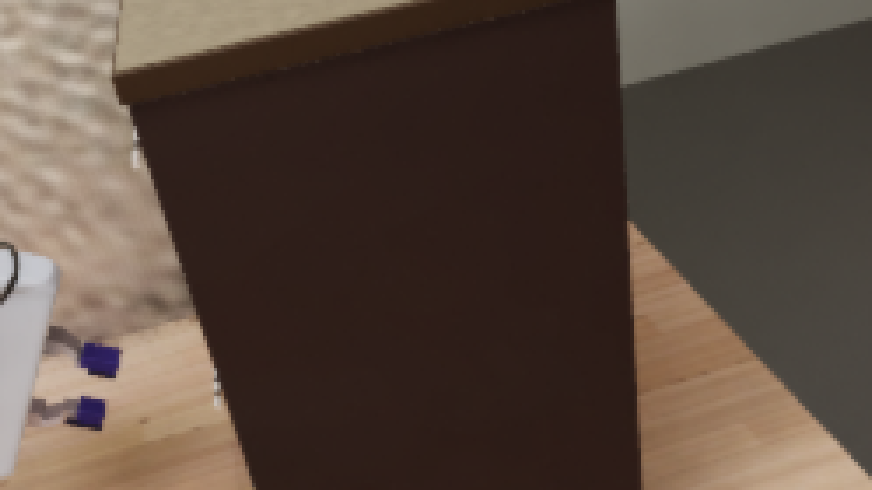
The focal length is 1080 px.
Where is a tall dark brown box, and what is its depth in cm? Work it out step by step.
Location: (428, 106)
Opposite edges: (182, 267), (626, 161)
Size in pixels = sqrt((626 - 182)^2 + (267 - 161)^2) = 456 px
Actual size: about 26.1 cm
Distance from the camera = focal length * actual size / size in pixels = 1080 * 26.1 / 456 = 61.8 cm
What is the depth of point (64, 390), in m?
1.14
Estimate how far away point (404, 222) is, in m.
0.62
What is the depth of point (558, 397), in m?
0.71
